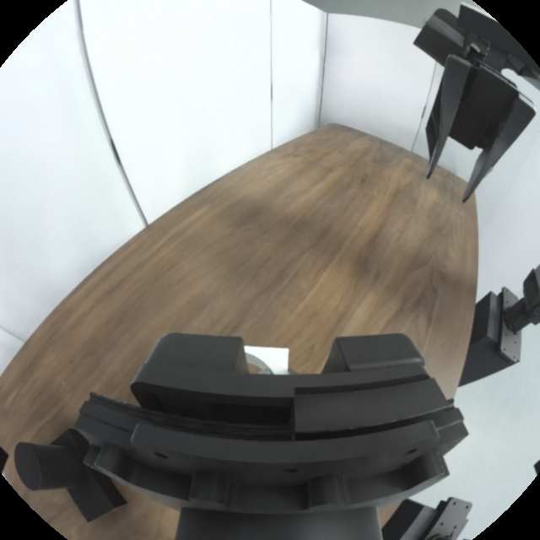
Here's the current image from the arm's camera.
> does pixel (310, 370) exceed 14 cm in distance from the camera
Yes
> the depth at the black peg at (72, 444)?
~15.3 cm
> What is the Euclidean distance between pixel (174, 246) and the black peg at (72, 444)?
~34.7 cm
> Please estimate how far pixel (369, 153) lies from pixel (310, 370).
~64.0 cm
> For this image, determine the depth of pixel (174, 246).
~37.4 cm
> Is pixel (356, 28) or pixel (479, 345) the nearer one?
Pixel (479, 345)
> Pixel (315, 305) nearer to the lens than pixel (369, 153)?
Yes
